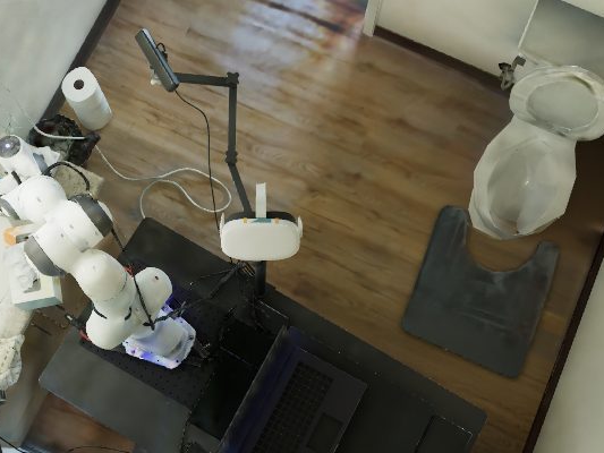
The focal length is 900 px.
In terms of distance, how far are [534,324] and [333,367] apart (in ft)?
4.279

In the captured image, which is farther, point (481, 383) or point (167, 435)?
point (481, 383)

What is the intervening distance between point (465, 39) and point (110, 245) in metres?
1.613

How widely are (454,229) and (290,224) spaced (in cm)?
173.2

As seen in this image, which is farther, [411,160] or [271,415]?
[411,160]

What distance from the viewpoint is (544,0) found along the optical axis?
3.085m

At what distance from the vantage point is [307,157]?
3.735m

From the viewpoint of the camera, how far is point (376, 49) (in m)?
3.871

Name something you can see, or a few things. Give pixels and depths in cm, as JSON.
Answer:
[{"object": "headset", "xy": [246, 240], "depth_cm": 203.8}, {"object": "toilet mat", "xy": [508, 314], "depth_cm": 359.3}, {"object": "laptop", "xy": [291, 381], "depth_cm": 256.9}]

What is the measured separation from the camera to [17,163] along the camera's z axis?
237.4cm

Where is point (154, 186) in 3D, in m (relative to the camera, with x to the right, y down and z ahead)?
(-0.604, -0.165, 3.677)

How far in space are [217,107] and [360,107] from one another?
60.8 cm

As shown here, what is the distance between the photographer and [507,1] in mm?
3233

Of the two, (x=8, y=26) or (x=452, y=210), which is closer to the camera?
(x=8, y=26)

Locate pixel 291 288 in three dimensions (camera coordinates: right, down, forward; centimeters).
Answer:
(-4.1, 24.7, 359.5)

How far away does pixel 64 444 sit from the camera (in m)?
3.409

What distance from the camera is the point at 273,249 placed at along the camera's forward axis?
2.047 metres

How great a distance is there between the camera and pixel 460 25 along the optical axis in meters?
3.513
